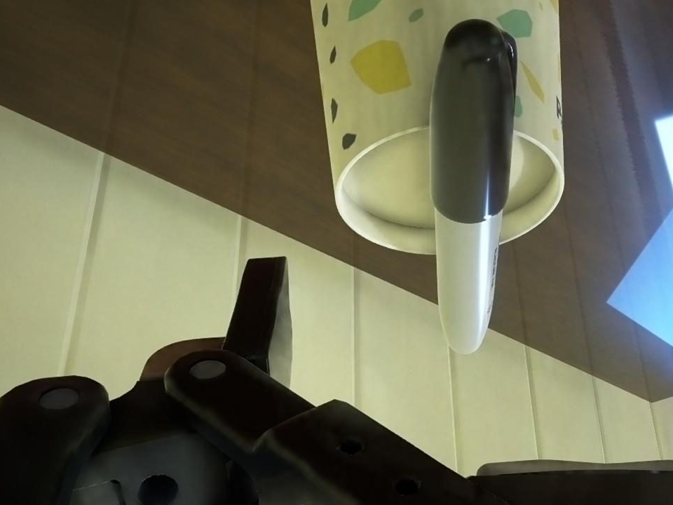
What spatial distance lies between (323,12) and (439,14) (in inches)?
1.63

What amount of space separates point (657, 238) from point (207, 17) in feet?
0.871

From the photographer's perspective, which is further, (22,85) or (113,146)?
(113,146)

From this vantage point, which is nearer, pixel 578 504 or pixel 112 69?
pixel 578 504

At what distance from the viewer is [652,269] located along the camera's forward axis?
47.2cm

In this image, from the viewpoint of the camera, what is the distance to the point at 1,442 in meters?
0.101

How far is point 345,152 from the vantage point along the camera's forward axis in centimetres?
20.9

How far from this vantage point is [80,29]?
1.051 feet

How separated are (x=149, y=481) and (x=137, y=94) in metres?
0.260

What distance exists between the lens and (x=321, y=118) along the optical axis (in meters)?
0.363

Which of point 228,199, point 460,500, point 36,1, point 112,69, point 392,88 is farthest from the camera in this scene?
point 228,199

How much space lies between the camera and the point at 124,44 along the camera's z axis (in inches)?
12.88

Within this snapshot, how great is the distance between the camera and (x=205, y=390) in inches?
4.30

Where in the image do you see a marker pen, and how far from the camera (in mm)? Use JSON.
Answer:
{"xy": [471, 248], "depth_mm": 208}

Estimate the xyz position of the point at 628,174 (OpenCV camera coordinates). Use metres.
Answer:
(0.138, -0.037, 0.396)

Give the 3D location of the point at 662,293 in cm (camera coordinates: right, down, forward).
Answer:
(19.3, 2.4, 49.6)

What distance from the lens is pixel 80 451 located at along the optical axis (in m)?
0.102

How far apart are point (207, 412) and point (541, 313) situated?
437 mm
